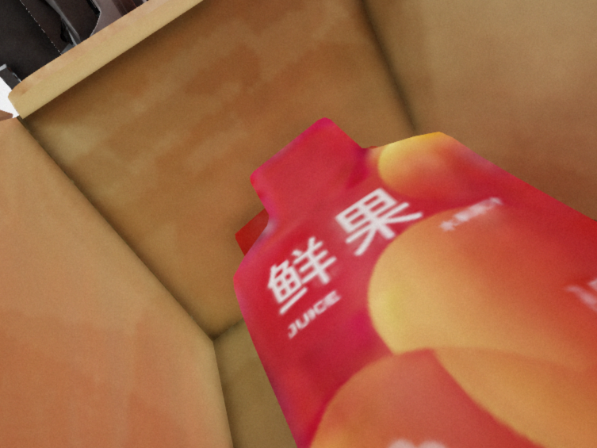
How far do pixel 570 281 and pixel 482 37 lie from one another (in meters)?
0.101

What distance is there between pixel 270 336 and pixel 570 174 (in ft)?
0.379

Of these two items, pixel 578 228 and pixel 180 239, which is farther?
pixel 180 239

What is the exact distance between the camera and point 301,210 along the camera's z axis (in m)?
0.111

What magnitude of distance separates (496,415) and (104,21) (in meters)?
0.153

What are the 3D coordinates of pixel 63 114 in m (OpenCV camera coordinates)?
(-0.089, -0.042, 0.150)

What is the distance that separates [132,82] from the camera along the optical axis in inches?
6.20

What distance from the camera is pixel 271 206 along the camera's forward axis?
11.8 centimetres

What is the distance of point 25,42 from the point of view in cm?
18.5

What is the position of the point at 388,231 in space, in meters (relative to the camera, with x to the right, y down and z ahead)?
(0.019, 0.002, 0.092)

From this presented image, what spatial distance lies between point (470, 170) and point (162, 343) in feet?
0.357

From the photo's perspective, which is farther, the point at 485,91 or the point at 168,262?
the point at 168,262

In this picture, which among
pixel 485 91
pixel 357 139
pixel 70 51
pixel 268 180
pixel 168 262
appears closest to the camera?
pixel 70 51

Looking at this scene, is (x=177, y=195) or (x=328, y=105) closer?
(x=177, y=195)

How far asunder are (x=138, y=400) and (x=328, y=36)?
0.164m

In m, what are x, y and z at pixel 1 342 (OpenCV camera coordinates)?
(-0.056, 0.022, 0.073)

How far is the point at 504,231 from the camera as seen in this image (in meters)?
0.081

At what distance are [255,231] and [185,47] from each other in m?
0.079

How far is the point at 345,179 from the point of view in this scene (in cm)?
11.1

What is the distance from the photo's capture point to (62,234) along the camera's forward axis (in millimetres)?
122

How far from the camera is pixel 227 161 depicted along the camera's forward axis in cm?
18.0

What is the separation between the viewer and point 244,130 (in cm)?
18.1

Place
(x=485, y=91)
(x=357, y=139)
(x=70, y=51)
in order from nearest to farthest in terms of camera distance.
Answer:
1. (x=70, y=51)
2. (x=485, y=91)
3. (x=357, y=139)
